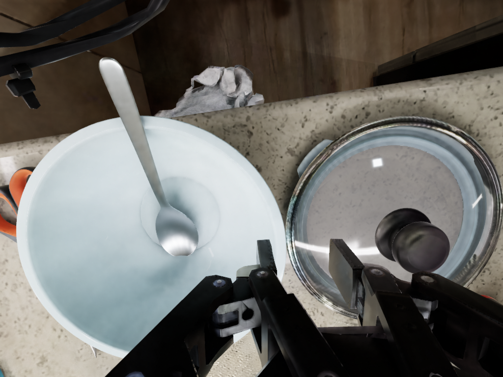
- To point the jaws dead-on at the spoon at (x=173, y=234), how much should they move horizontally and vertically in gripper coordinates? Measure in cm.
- You'd move 10.1cm to the left and 2.9cm down.
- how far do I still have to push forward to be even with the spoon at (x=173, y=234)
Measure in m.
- About 0.104m.
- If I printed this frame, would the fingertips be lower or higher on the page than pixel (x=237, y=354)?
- In the frame, the fingertips appear higher than pixel (x=237, y=354).
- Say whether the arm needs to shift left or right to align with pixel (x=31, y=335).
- I'm going with left.
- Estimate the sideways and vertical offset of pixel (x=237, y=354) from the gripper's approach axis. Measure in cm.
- Go 4.1cm to the left and 17.6cm down.
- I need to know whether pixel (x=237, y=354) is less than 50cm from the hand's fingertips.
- yes
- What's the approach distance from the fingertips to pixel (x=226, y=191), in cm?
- Something like 9.5cm.
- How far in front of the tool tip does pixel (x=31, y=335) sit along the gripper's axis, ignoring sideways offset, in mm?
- About 116mm, forward only.
